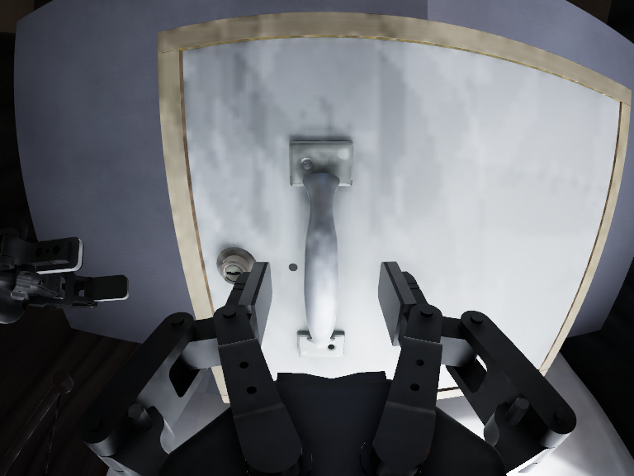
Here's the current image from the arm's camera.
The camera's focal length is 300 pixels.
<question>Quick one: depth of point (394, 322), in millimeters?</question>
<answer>117 mm.</answer>
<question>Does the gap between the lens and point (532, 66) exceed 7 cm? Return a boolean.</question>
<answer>true</answer>
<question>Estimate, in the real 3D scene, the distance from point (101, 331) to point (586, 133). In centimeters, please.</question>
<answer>~71.8 cm</answer>
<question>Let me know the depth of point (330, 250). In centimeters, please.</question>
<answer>Point (330, 250) sits about 13.3 cm away.</answer>
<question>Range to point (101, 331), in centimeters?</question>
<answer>About 46.3 cm from the camera.</answer>
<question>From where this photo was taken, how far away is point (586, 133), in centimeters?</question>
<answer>I'd say 12.7 cm.</answer>
